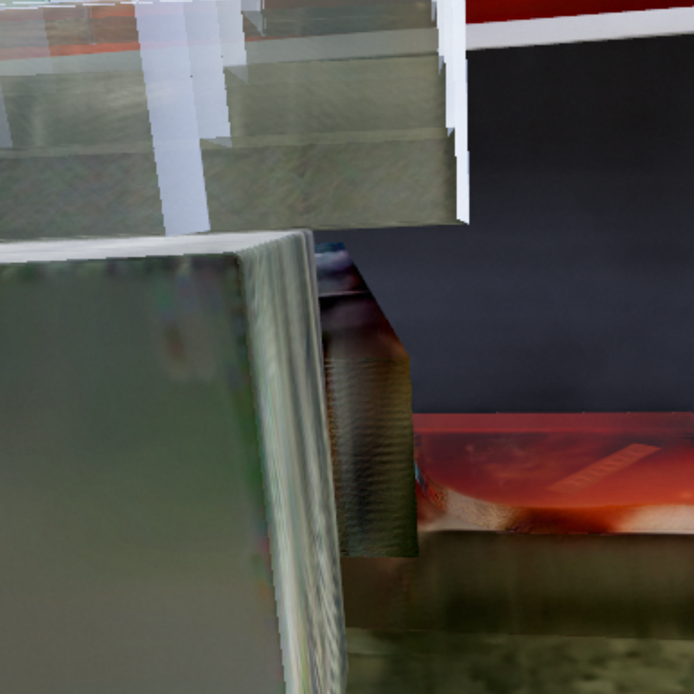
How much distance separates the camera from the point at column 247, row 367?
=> 25 cm
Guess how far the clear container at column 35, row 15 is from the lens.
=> 24 cm
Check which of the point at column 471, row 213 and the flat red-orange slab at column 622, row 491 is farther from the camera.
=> the point at column 471, row 213
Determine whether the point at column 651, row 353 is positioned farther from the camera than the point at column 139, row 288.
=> yes
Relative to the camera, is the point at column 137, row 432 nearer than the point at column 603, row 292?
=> yes
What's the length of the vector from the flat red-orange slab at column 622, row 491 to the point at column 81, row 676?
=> 36 cm
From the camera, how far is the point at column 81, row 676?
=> 27 cm
